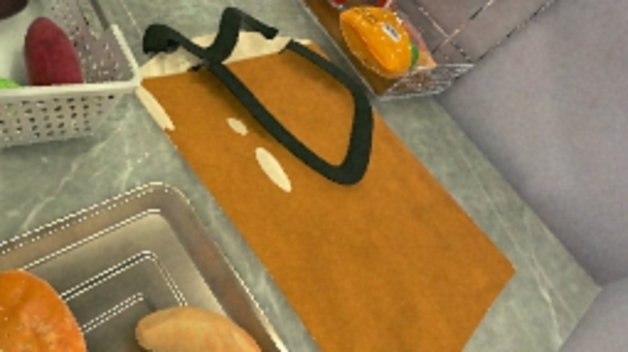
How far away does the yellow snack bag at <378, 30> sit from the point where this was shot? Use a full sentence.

As far as I can tell, the yellow snack bag at <378, 30> is 692mm from the camera.

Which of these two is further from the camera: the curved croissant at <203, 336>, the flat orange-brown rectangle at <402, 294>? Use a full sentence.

For the curved croissant at <203, 336> versus the flat orange-brown rectangle at <402, 294>, the deeper object is the flat orange-brown rectangle.

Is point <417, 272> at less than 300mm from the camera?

no

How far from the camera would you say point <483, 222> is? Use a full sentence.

The camera is separated from point <483, 222> by 715mm.

